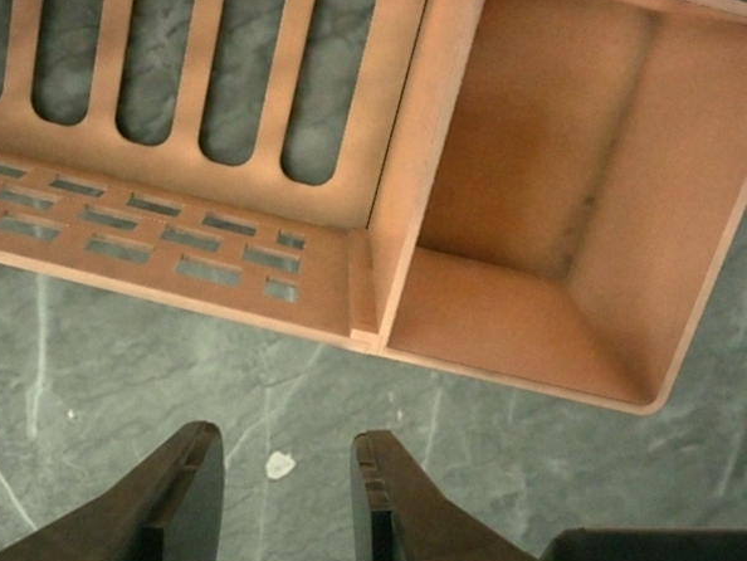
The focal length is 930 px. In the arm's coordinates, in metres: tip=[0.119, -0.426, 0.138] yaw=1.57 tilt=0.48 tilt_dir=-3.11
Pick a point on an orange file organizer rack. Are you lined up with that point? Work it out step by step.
Orange file organizer rack: at (487, 206)
Spot straight below the gripper: (314, 202)
Error right in the picture ≈ 0.051 m
Error up in the picture ≈ -0.001 m
Picture right, in the arm's axes = (cos(yaw), sin(yaw)) = (cos(1.57), sin(1.57)) = (0.001, 1.000)
Picture up, in the arm's axes = (-sin(yaw), cos(yaw)) = (-1.000, 0.001)
Move = error right × picture right + error up × picture up = 0.051 × (0.001, 1.000) + (-0.001) × (-1.000, 0.001) = (0.001, 0.051) m
Target = tip + move = (0.119, -0.426) + (0.001, 0.051) = (0.120, -0.375) m
Length of the move = √(0.001² + 0.051²) = 0.051 m
Lined up (within 0.02 m)? 0.051 ≥ 0.02, so no
